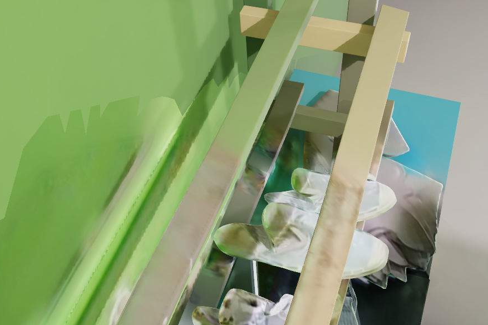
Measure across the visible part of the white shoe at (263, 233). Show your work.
Physical span ≈ 9.1 cm
Edges: (257, 261), (271, 202)
Span in the image = sqrt((271 - 257)^2 + (261 - 202)^2) = 61 px
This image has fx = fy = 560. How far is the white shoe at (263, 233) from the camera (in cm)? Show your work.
Depth = focal length * physical span / span in the image = 560 * 9.1 / 61 = 83.5 cm
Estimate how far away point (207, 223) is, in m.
0.622
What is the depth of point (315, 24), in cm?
86.5
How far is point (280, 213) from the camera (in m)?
0.782
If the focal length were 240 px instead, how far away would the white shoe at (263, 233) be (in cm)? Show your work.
Depth = focal length * physical span / span in the image = 240 * 9.1 / 61 = 35.8 cm
